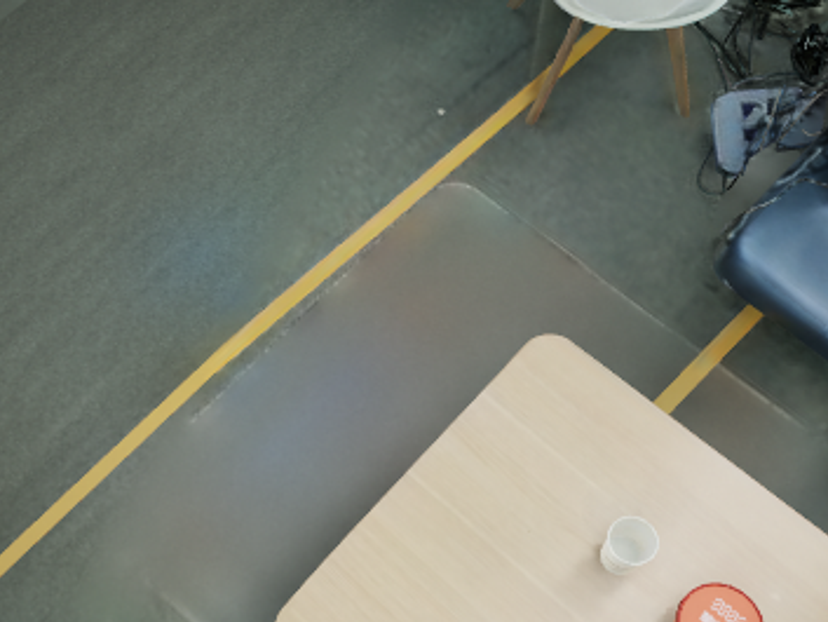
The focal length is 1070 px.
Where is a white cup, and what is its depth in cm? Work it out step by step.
Pixel: (632, 538)
Endpoints: (609, 528), (644, 562)
Apparent size = √((644 − 609)² + (562 − 528)²) = 49 px
Physical size ≈ 7.6 cm
Depth = focal length × physical size ÷ apparent size = 1070 × 7.6 ÷ 49 = 166.0 cm
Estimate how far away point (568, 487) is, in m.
1.68
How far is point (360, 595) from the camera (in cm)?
161.7
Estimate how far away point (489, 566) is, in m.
1.63
